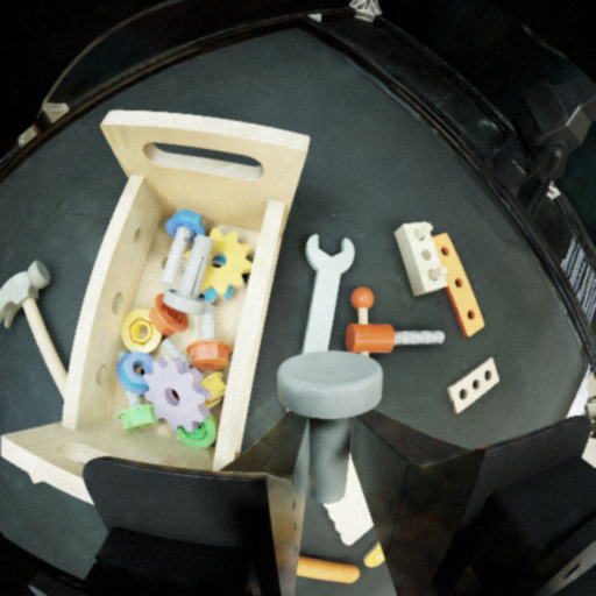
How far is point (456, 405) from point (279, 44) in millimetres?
528

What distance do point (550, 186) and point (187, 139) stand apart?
53.9 cm

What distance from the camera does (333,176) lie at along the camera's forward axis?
0.291 metres

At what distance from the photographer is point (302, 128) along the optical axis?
0.299 m

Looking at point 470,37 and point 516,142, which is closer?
point 516,142

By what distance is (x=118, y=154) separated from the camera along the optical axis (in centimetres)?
15.6

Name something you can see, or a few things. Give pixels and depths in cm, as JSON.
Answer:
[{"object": "toy vise screw", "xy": [369, 334], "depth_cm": 23.5}, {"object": "hammer", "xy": [25, 282], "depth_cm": 19.2}, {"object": "short wooden strip", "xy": [469, 390], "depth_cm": 26.2}]

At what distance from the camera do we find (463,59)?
1.230 feet

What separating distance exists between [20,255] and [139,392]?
211 millimetres

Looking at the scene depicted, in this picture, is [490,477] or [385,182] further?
[385,182]

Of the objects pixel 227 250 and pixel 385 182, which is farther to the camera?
pixel 385 182

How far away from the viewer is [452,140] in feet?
1.107

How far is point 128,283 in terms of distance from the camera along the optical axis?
0.202 metres

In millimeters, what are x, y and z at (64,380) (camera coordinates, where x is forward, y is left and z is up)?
(193, 198, -70)

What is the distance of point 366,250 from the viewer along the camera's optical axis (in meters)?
0.278

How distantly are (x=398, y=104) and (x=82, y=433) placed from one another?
0.497 m

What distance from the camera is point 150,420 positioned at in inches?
7.11

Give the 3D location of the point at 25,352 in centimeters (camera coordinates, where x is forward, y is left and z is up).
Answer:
(19.9, 26.4, -5.2)
